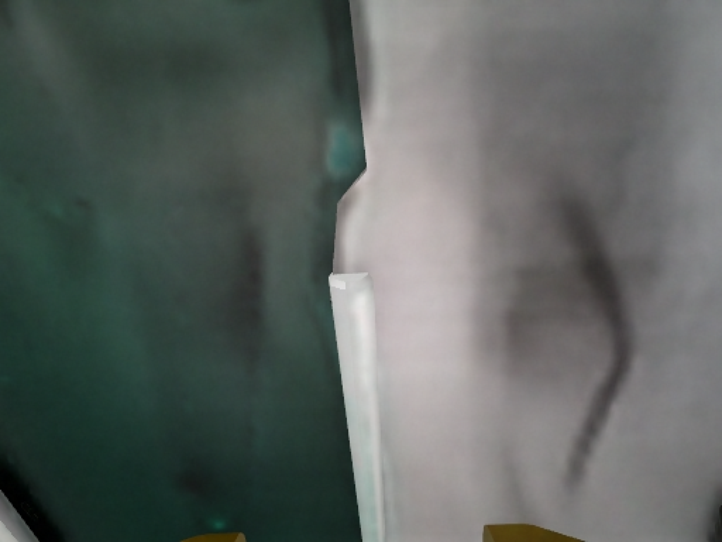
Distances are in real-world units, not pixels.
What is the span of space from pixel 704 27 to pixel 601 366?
0.045 metres

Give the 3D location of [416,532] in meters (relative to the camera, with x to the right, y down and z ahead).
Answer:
(0.009, 0.040, 0.125)

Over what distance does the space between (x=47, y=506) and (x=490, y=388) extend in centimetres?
7.1

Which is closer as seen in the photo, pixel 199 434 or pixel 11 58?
pixel 11 58

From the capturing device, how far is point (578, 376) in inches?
4.34

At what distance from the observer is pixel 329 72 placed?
0.313ft

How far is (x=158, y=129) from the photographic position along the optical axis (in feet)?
0.323

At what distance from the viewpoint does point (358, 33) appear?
0.089m

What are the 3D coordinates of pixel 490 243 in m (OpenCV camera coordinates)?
(0.016, -0.003, 0.101)

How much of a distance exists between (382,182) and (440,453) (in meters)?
0.043

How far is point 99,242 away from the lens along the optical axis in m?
0.105

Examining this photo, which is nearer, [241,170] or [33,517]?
[241,170]

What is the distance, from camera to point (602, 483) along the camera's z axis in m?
0.120

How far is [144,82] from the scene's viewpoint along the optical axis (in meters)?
0.096

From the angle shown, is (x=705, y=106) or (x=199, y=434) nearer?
(x=705, y=106)

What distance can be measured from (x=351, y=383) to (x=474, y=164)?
33mm

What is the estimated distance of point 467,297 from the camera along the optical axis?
10.5 cm
